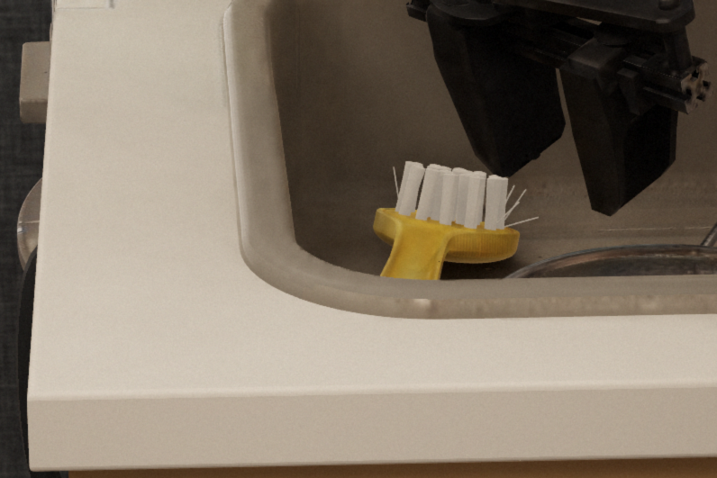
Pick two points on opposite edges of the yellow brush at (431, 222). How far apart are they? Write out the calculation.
Real span ≈ 4.1 cm
Edges: (375, 216), (519, 232)
Apparent span = √((519 − 375)² + (232 − 216)²) = 145 px
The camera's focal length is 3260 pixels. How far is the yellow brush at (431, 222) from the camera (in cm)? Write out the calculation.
Distance = focal length × real span / apparent span = 3260 × 4.1 / 145 = 92.2 cm
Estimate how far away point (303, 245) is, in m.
0.928
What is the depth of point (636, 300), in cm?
71.8
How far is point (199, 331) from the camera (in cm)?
71.2
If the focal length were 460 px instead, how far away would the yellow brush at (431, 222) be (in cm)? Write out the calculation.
Distance = focal length × real span / apparent span = 460 × 4.1 / 145 = 13.0 cm
